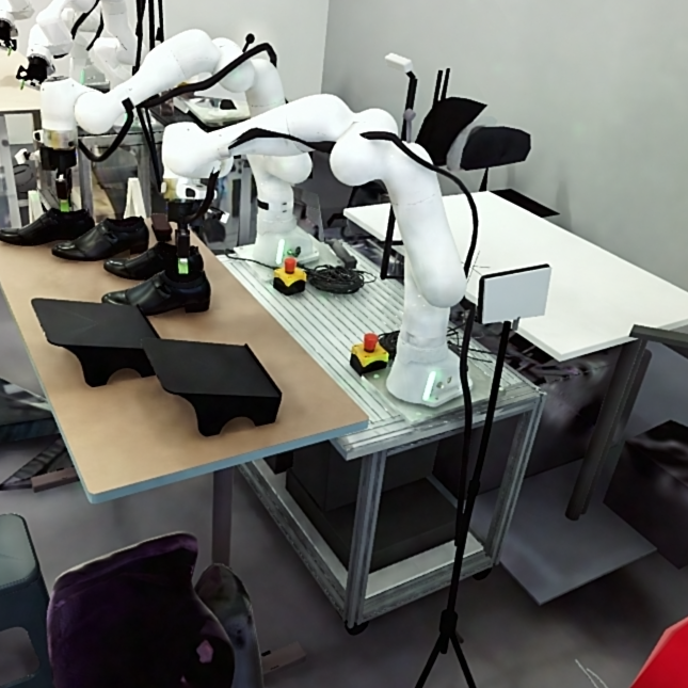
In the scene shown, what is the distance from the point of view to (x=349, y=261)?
2530mm

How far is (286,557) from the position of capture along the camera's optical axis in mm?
2430

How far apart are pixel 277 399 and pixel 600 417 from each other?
136.6cm

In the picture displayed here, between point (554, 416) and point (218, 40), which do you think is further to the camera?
point (554, 416)

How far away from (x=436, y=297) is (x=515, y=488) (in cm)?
81.7

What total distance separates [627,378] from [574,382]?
327 mm

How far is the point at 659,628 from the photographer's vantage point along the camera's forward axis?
2.348 metres

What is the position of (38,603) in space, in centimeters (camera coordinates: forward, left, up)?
(172.6, 69.7, -59.2)

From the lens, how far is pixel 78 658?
3.872 feet

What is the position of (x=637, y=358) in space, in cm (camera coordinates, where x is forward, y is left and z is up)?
(240.7, -92.5, -4.7)

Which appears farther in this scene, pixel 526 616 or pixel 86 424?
pixel 526 616

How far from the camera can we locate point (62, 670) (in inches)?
45.98

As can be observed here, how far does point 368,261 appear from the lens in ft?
8.683

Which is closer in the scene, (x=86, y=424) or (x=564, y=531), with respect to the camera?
(x=86, y=424)

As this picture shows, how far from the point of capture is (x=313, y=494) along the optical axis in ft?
7.689

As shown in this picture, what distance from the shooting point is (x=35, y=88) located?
3.108 m

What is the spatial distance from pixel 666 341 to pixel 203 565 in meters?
1.521
